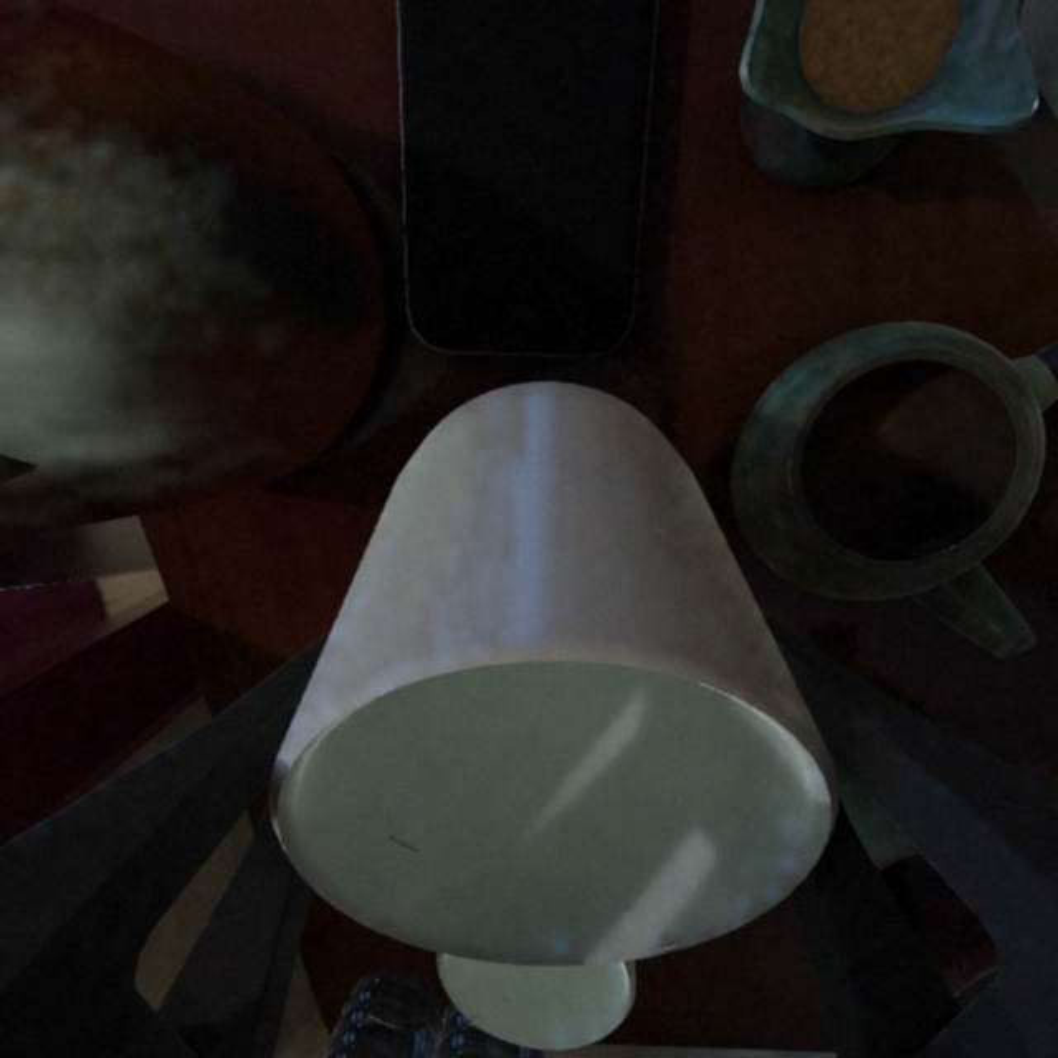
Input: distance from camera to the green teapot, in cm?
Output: 24.1 cm
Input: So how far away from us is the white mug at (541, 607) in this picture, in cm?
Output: 6.6 cm
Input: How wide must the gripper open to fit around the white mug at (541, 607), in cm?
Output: 7.1 cm
